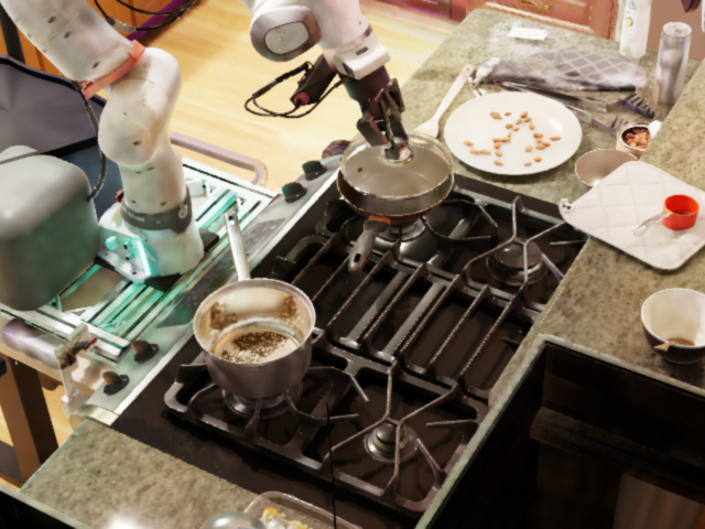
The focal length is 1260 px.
Please report the distance between the lens and the spot at pixel (220, 436). I'd say 1.88 m.
What is the distance between the camera and the glass lid at (358, 160)? It's 2.14 m away.
Can you tell me whether the white plate at (481, 132) or the saucepan at (261, 356) is closer to the camera? the saucepan
Need depth of the stove grate at (414, 321) from the camera. 2.01 m or so.
Which is further off, the spot at pixel (409, 438) or the spot at pixel (567, 32)? The spot at pixel (567, 32) is the more distant one.
hey which is further back, the spot at pixel (648, 216) or the spot at pixel (632, 159) The spot at pixel (632, 159) is further.
What's the z-distance of the spot at pixel (295, 295) from the camera? Roughly 1.90 m from the viewpoint.
Quick check: how far is the glass lid at (358, 160) from the white plate at (481, 132)? I'd say 0.37 m.
